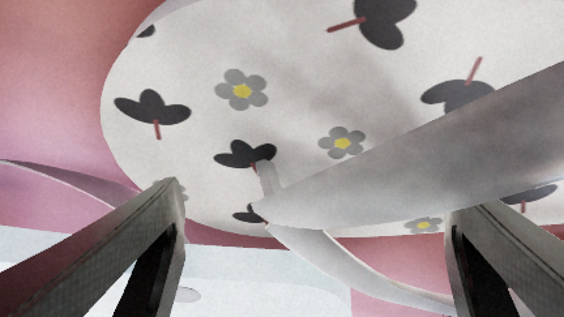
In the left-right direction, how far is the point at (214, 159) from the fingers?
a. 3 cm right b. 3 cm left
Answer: b.
